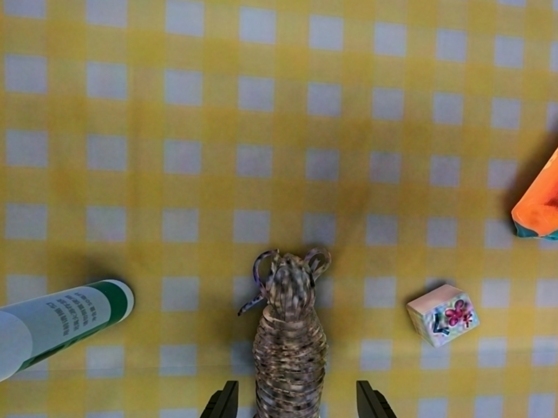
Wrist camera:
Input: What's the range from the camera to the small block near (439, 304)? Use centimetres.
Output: Approx. 14.8 cm
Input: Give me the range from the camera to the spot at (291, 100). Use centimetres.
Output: Approx. 17.1 cm
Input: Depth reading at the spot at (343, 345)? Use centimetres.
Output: Approx. 16.7 cm
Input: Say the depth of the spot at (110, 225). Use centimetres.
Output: Approx. 16.9 cm
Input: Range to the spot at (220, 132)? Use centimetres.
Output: Approx. 17.1 cm
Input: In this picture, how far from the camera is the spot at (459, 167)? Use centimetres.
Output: Approx. 17.0 cm
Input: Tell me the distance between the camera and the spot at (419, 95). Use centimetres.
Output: Approx. 17.1 cm
